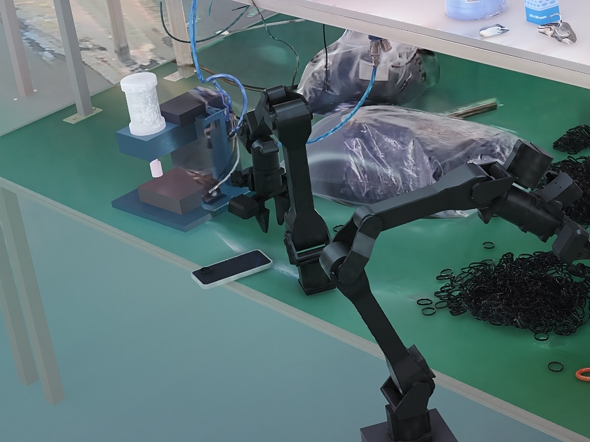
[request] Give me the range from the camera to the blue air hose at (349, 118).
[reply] About 13.1 feet.
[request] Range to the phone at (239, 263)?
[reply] About 12.5 feet.
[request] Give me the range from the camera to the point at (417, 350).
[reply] About 10.1 feet.
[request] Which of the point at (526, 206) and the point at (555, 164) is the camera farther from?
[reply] The point at (555, 164).
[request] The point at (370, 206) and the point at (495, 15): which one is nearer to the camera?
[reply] The point at (370, 206).
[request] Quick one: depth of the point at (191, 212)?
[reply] About 13.3 feet.
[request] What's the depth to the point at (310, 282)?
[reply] About 12.0 feet.
